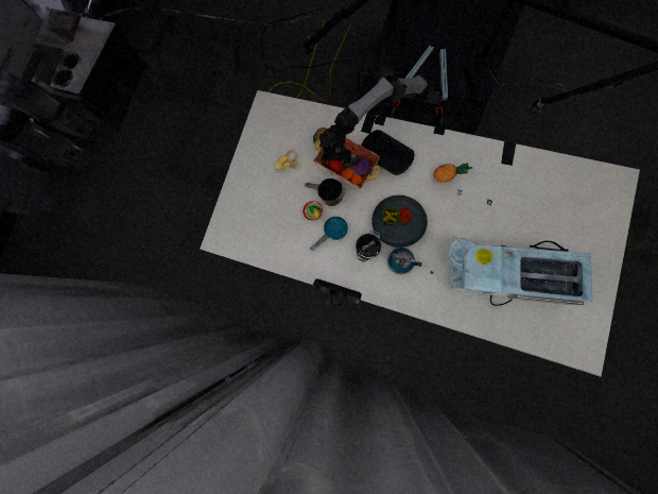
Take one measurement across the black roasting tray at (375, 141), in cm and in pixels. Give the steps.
Actual size ≈ 25.6 cm
Opposite edges: (365, 138), (409, 166)
Apparent size = √((409 - 365)² + (166 - 138)²) = 52 px
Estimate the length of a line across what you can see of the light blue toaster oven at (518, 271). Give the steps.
Actual size ≈ 20.1 cm
Opposite edges: (518, 299), (519, 247)
Apparent size = √((519 - 518)² + (299 - 247)²) = 52 px
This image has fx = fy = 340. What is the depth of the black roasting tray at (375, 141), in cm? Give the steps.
Distance = focal length × actual size / apparent size = 340 × 25.6 / 52 = 167.4 cm
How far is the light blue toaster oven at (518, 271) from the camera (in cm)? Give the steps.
Distance = focal length × actual size / apparent size = 340 × 20.1 / 52 = 131.4 cm
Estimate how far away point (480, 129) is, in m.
2.427
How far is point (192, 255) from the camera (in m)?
2.575
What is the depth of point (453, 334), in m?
2.204
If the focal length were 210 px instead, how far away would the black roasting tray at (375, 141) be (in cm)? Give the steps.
Distance = focal length × actual size / apparent size = 210 × 25.6 / 52 = 103.4 cm
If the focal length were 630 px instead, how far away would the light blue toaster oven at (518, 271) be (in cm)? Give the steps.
Distance = focal length × actual size / apparent size = 630 × 20.1 / 52 = 243.5 cm
